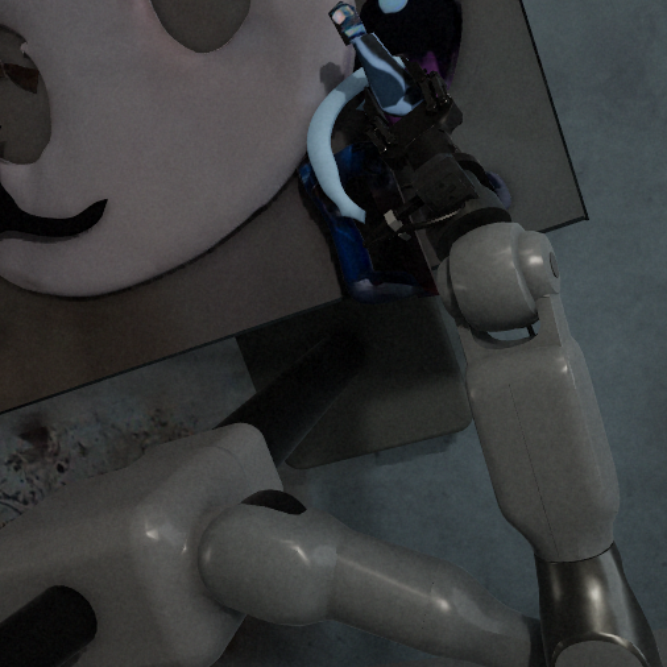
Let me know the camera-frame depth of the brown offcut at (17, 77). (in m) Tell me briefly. I'd estimate 1.011 m.
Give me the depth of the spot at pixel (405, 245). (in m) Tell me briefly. I'd estimate 0.875 m.
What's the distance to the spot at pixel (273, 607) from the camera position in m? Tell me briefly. 0.632 m or so.
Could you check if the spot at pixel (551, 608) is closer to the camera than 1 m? Yes
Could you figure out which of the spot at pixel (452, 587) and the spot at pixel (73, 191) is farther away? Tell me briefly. The spot at pixel (73, 191), I'd say.
